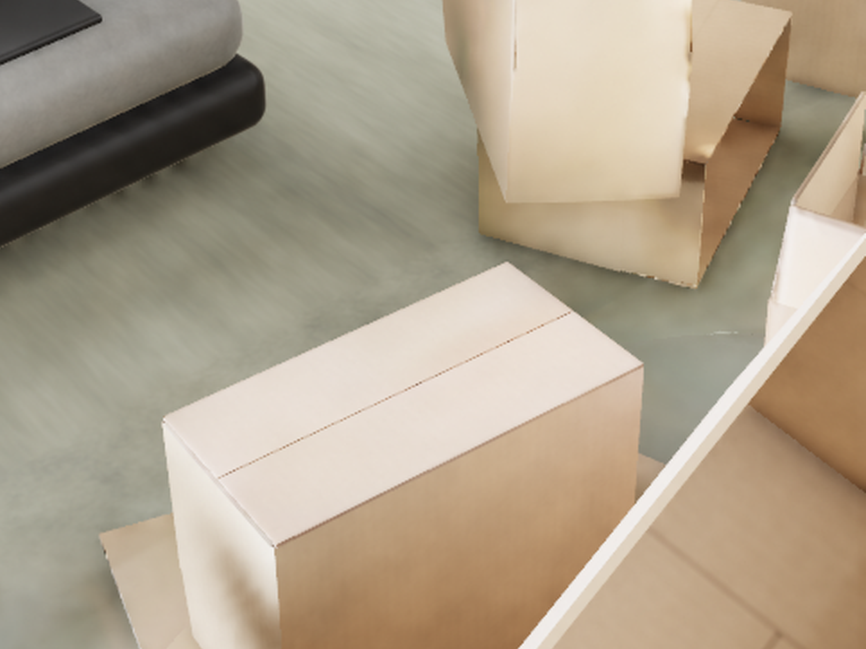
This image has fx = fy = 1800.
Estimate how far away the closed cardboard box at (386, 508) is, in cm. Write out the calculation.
Physical size ≈ 32.1 cm
Edge pixels: (190, 616), (643, 367)
Size in the image = √((643 - 190)² + (616 - 367)²) = 517 px
Distance = focal length · physical size / size in the image = 1800 · 32.1 / 517 = 111.8 cm
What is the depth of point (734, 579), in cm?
63.4
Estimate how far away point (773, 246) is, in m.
1.514
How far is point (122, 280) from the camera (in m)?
1.551
